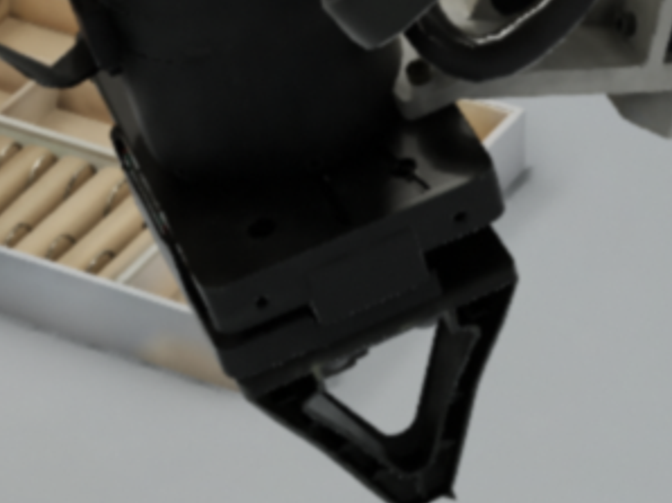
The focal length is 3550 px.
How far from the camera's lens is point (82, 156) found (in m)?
1.218

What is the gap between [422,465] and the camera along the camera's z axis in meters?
0.777

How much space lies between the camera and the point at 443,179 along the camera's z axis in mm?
709

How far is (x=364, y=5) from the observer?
0.638 meters

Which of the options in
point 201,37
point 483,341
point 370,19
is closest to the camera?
point 370,19

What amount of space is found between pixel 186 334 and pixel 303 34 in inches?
17.63

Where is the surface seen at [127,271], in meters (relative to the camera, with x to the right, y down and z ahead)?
(-0.068, 0.007, 1.152)

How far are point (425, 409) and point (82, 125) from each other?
0.506 m

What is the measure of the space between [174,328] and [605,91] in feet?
1.367

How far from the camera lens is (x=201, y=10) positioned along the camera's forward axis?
0.691m

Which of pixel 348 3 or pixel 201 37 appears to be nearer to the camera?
pixel 348 3

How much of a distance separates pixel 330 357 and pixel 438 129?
52mm

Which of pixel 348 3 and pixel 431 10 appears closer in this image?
pixel 348 3

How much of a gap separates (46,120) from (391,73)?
1.807 feet

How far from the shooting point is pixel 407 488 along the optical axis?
2.578ft

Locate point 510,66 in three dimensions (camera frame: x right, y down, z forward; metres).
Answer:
(0.035, -0.037, 0.706)

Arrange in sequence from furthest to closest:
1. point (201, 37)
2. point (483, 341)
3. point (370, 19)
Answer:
point (483, 341), point (201, 37), point (370, 19)

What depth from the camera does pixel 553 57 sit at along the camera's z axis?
29.06 inches

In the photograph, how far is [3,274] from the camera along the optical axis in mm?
1169

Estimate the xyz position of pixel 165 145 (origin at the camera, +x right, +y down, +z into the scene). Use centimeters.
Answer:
(-3.5, -2.2, 72.5)

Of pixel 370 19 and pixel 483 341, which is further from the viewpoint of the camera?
pixel 483 341

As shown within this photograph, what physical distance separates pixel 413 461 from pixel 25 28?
0.565 metres

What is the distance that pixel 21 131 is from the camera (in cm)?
122.7
